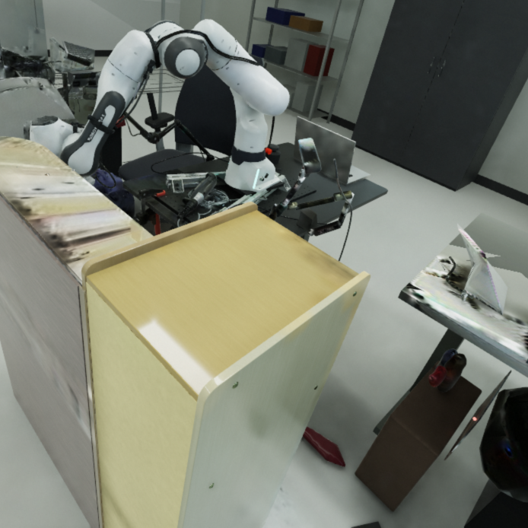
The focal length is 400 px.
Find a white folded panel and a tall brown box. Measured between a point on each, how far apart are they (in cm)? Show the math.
White folded panel: at (492, 287), depth ≈ 104.9 cm
Tall brown box: at (410, 443), depth ≈ 121.2 cm
Difference in the image plane ≈ 50.7 cm
Depth difference = 121.2 - 104.9 = 16.3 cm
Distance = √(difference in the image plane² + depth difference²) = √(50.7² + 16.3²) = 53.3 cm
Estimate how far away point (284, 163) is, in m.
1.887
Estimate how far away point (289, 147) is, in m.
2.076
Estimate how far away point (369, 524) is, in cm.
130.5
